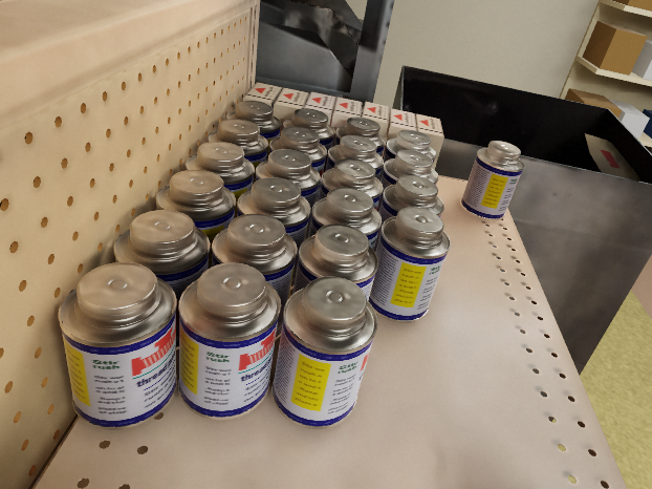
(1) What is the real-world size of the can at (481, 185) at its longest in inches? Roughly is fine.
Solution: 4 inches or so.
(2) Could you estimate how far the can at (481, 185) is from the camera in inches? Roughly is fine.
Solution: It's 26 inches away.
